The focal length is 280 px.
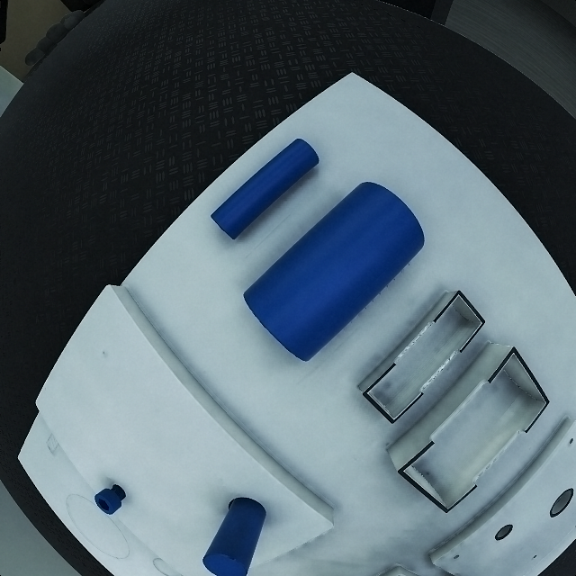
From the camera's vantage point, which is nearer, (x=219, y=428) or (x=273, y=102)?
(x=219, y=428)

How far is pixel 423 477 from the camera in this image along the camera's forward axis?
0.097 metres

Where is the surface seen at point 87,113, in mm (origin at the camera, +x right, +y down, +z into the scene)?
(-160, -139, 153)

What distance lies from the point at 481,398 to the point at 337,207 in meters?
0.105

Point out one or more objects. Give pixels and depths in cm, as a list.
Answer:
- blue peg (236, 553): 6.2 cm
- thin blue rod (292, 170): 10.5 cm
- large blue cylinder (356, 250): 8.0 cm

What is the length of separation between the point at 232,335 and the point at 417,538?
0.481 feet

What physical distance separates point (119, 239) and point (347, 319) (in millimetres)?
128

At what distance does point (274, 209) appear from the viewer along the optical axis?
0.386 ft

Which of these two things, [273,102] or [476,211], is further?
[273,102]

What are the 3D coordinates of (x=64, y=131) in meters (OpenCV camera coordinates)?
(-0.187, -0.130, 0.155)

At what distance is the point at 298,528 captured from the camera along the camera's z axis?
91 millimetres

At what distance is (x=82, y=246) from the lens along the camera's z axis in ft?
0.455

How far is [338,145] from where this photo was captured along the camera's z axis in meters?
0.117

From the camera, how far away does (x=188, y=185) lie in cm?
13.2

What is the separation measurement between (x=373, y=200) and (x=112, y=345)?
0.121 meters

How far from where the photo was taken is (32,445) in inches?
4.97

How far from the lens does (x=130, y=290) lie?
0.123 m
